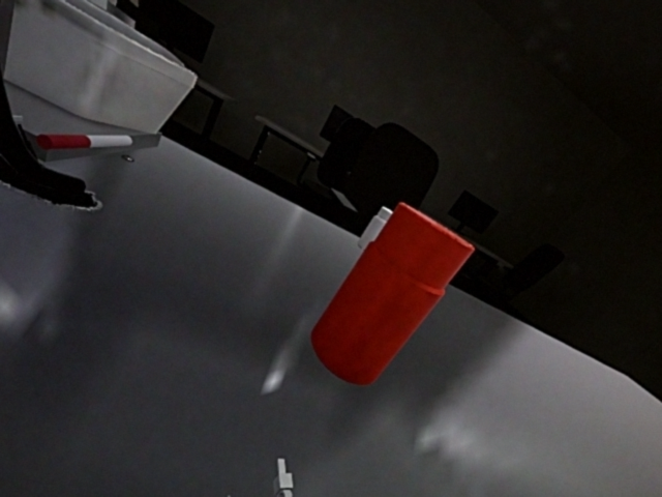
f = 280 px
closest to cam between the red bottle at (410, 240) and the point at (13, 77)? Between the point at (13, 77) and the red bottle at (410, 240), the nearer to the camera turns out to be the red bottle at (410, 240).
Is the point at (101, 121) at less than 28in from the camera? yep
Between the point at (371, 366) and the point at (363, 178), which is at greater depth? For the point at (371, 366) versus the point at (363, 178), the deeper object is the point at (363, 178).
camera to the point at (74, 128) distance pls In camera coordinates, the point at (74, 128) has a depth of 9.5in.
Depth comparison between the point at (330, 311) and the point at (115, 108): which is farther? Checking the point at (330, 311) against the point at (115, 108), the farther from the camera turns out to be the point at (115, 108).
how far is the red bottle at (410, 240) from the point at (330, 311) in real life The point at (330, 311) and the red bottle at (410, 240) are 2.7in apart.
